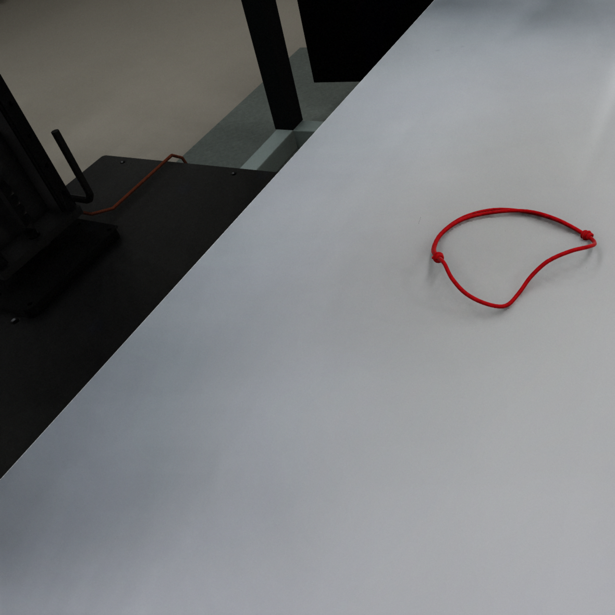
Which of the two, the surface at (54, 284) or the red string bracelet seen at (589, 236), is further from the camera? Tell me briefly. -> The surface at (54, 284).
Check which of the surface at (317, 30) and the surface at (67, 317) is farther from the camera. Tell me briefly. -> The surface at (317, 30) is the farther one.
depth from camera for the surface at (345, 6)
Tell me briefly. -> 1488 millimetres, roughly.
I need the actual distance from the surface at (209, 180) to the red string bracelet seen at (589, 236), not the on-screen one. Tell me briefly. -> About 709 millimetres, straight-line.
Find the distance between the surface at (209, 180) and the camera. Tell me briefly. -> 841 millimetres from the camera.
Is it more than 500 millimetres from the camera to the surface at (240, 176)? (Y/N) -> Y
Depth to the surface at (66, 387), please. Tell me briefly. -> Depth: 594 millimetres.
